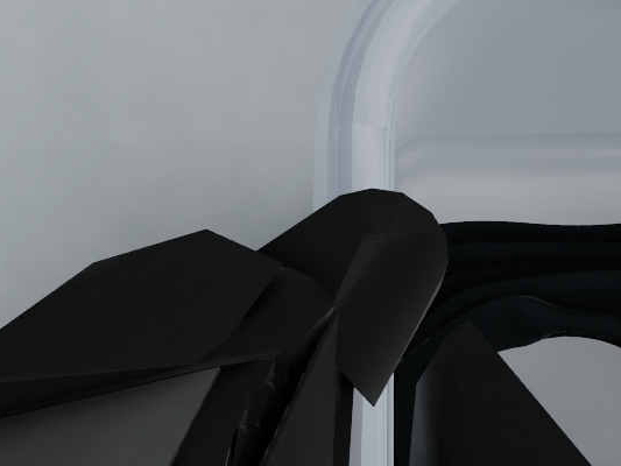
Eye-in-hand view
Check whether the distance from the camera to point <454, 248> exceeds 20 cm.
no
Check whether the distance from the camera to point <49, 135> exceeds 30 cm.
no
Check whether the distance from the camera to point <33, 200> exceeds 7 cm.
yes
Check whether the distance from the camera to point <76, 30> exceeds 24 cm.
no
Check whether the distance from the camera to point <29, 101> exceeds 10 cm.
yes
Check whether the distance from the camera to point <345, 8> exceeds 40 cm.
no
